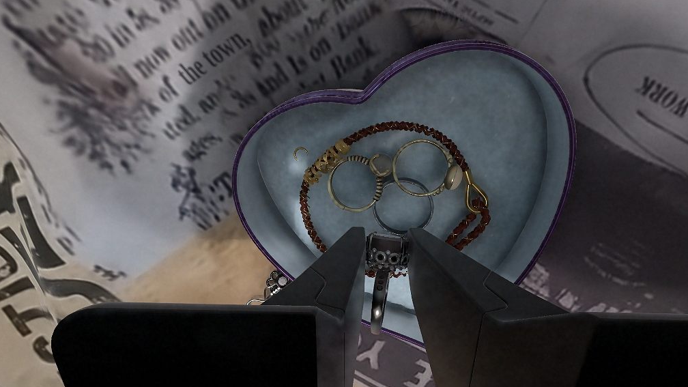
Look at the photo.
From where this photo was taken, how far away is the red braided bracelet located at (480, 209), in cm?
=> About 11.7 cm.
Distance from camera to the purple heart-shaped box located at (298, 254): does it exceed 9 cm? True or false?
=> True.
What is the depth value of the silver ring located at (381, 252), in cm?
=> About 10.1 cm.
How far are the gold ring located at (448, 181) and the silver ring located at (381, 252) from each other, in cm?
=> About 3.4 cm.
